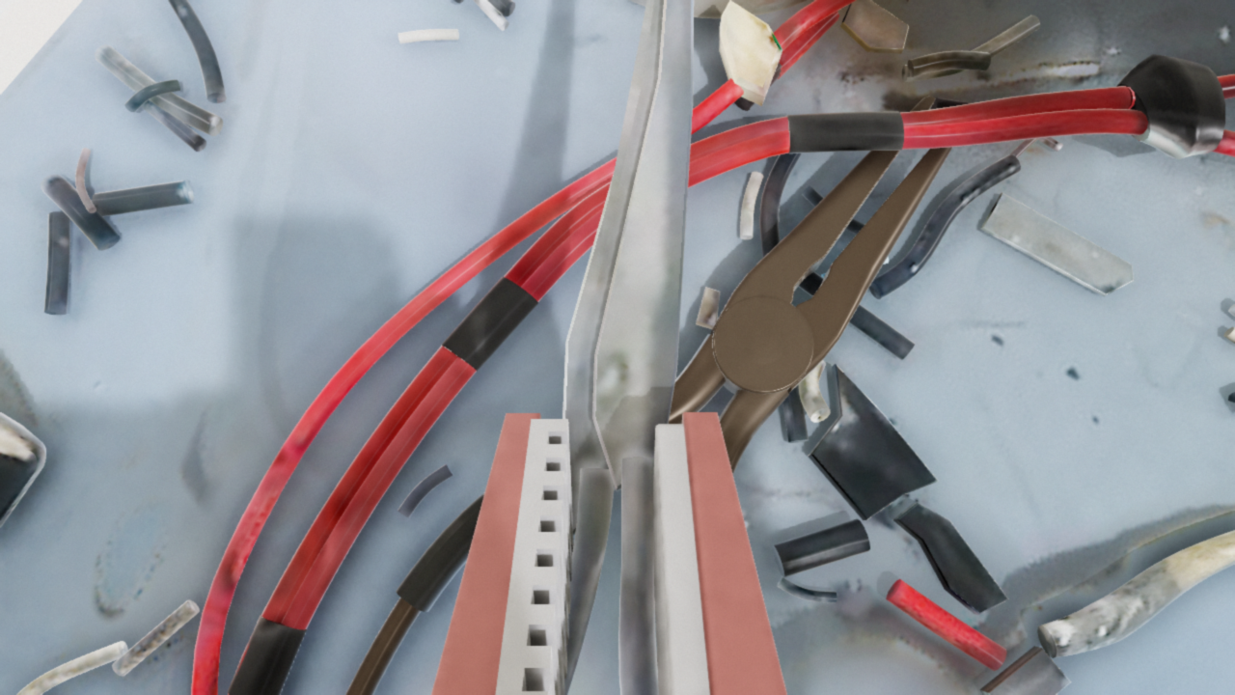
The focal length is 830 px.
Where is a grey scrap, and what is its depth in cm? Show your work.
Pixel: (1109, 275)
Edge pixels: (991, 210), (1125, 285)
Apparent size = sqrt((1125 - 991)^2 + (285 - 210)^2) = 154 px
Actual size: about 2.9 cm
Depth = focal length * actual size / apparent size = 830 * 2.9 / 154 = 15.6 cm
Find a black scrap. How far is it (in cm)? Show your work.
Pixel: (860, 444)
Edge pixels: (824, 475), (889, 420)
Apparent size = sqrt((889 - 824)^2 + (475 - 420)^2) = 85 px
Actual size: about 1.6 cm
Depth = focal length * actual size / apparent size = 830 * 1.6 / 85 = 15.6 cm
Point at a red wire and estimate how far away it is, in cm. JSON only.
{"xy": [303, 429], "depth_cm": 15.2}
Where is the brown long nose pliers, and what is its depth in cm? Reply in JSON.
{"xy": [754, 328], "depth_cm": 14.8}
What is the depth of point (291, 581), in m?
0.144
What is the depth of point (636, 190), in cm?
10.8
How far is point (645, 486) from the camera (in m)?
0.096
